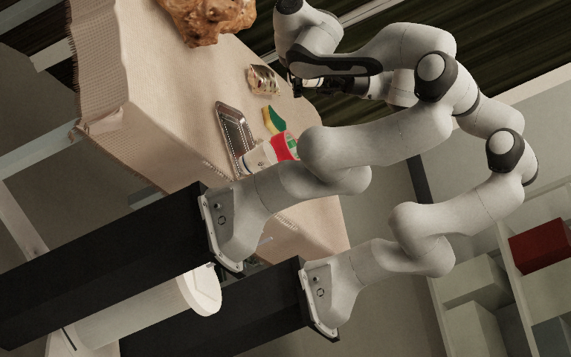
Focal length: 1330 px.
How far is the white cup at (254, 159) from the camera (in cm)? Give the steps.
Real span ≈ 10.4 cm
Opposite edges: (240, 166), (273, 150)
Apparent span = √((273 - 240)² + (166 - 150)²) = 37 px
Distance = focal length · real span / apparent span = 1330 · 10.4 / 37 = 373.8 cm
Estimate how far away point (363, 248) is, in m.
3.598
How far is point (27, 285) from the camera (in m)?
3.438
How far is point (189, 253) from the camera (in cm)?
330.2
